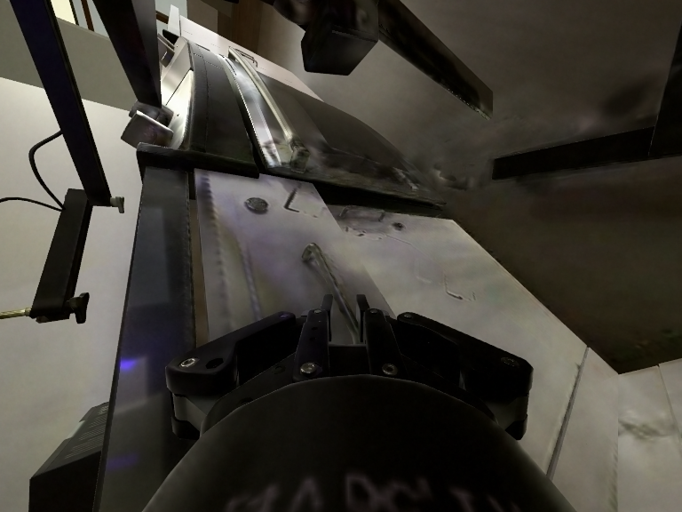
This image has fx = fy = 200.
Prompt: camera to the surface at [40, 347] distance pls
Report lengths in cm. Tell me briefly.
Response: Roughly 53.6 cm from the viewpoint.

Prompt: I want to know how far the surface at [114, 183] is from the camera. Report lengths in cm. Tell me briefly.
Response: About 97.5 cm from the camera.

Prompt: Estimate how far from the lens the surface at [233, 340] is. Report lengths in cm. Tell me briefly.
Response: Roughly 8.9 cm from the viewpoint.

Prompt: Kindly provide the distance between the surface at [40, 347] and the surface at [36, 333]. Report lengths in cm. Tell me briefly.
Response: That's roughly 4.4 cm.

